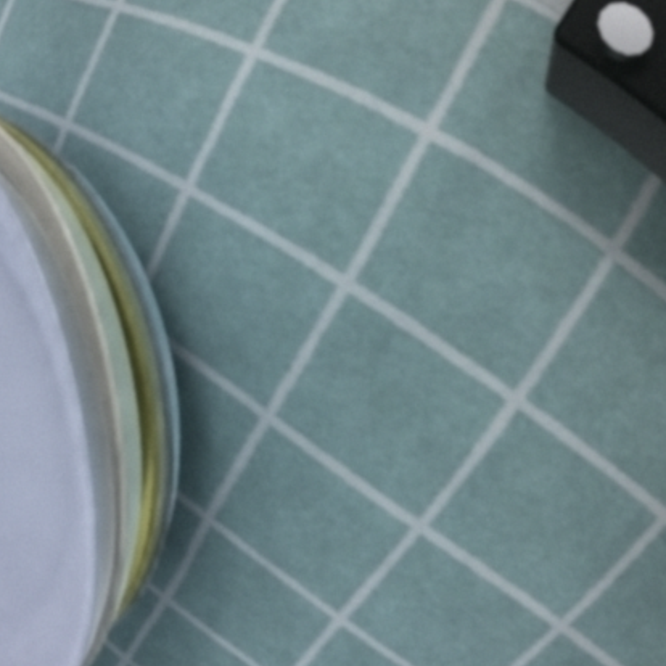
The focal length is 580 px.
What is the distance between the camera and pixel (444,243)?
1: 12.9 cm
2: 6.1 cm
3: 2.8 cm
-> 1
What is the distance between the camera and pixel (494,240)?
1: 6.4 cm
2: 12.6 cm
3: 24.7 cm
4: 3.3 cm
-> 2
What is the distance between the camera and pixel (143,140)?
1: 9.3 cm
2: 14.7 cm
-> 2
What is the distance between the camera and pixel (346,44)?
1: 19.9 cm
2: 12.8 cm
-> 2
